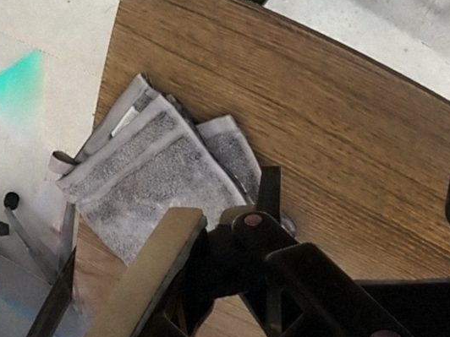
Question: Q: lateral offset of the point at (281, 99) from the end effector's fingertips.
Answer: 3 centimetres to the left

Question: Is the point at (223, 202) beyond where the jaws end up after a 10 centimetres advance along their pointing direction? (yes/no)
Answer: yes

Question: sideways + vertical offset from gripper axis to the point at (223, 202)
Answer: 8 centimetres to the left, 10 centimetres down

